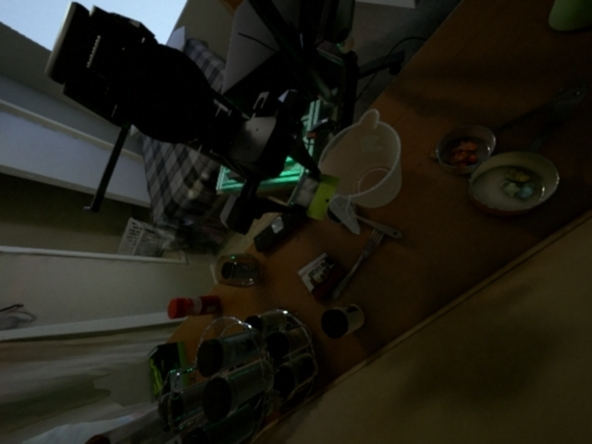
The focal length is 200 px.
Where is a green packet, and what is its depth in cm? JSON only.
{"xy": [313, 183], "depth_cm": 30.9}
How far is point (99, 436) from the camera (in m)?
0.315
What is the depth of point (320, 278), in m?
0.422
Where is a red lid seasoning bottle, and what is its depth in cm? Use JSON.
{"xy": [203, 302], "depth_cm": 58.8}
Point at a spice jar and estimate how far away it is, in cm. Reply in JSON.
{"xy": [239, 342], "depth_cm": 29.7}
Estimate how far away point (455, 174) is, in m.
0.347
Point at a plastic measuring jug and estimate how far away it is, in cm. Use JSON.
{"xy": [363, 179], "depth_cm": 44.2}
